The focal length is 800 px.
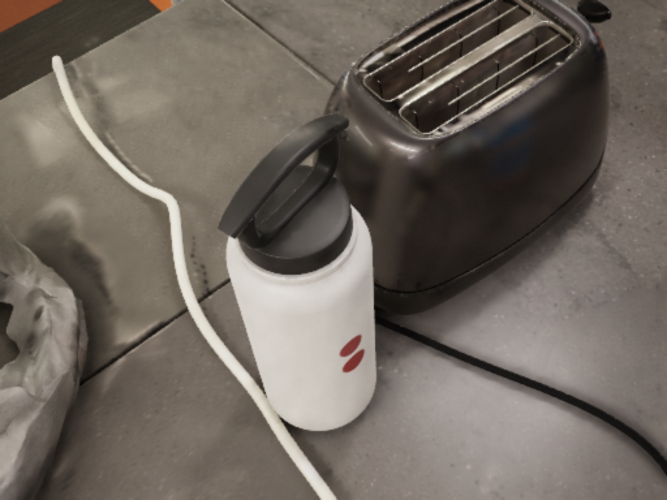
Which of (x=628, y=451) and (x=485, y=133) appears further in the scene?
(x=628, y=451)

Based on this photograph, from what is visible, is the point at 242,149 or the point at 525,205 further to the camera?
the point at 242,149

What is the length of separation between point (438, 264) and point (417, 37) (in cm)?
17.8

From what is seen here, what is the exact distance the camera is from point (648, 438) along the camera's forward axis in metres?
0.613

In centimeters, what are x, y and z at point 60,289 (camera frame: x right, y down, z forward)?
(-23.8, 3.5, 69.6)

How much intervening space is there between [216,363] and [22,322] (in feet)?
0.562

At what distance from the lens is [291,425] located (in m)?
0.635

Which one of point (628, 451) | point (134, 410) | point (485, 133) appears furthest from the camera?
point (134, 410)

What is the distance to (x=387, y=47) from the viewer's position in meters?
0.616

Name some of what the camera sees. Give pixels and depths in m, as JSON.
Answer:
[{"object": "white water bottle", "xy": [280, 313], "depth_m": 0.473}, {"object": "black cable", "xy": [653, 449], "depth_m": 0.599}]

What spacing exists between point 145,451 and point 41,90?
1.462 ft

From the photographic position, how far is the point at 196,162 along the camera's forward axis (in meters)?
0.802

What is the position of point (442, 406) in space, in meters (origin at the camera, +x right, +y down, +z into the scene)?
(0.087, 0.125, 0.636)

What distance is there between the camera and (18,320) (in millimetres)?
684

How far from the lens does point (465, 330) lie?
0.673 meters

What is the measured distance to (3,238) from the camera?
0.690 meters

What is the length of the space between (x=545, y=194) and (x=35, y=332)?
1.420 feet

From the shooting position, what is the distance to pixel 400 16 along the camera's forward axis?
900 mm
